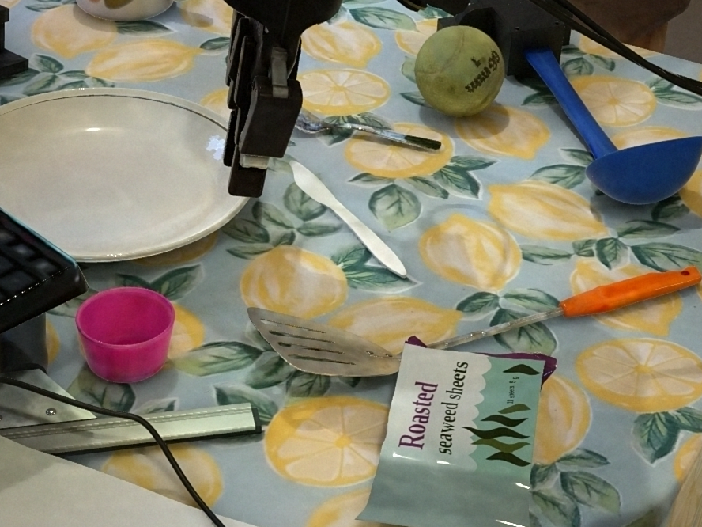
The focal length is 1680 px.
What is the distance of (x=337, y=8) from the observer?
1.01 meters

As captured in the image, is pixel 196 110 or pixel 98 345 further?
pixel 196 110

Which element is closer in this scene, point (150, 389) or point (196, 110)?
point (150, 389)

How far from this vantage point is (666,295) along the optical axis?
3.580 ft

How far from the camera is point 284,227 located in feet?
3.75

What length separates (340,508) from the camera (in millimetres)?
920

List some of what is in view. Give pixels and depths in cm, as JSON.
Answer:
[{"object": "seaweed snack pack", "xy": [469, 402], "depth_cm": 93.7}, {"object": "green ball", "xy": [464, 57], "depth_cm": 122.8}, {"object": "slotted spatula", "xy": [345, 341], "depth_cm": 102.0}, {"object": "steel teaspoon", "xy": [312, 124], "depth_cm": 125.3}, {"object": "thin white utensil", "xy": [314, 189], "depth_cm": 117.8}]

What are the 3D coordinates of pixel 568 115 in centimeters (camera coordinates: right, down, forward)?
(16.3, -11.1, 125.6)

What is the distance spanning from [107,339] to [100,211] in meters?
0.14

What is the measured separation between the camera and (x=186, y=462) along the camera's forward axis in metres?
0.95

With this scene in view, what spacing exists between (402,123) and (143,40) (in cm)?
23.8

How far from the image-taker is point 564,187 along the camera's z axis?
119.3 centimetres

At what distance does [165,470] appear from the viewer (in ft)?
3.08

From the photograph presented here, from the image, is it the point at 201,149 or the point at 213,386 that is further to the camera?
the point at 201,149

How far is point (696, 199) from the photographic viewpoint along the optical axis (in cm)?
118.8

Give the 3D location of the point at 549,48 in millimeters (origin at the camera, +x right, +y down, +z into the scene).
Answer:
(156, -168, 1313)

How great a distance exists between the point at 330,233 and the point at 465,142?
6.28 inches

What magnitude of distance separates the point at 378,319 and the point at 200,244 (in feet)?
0.46
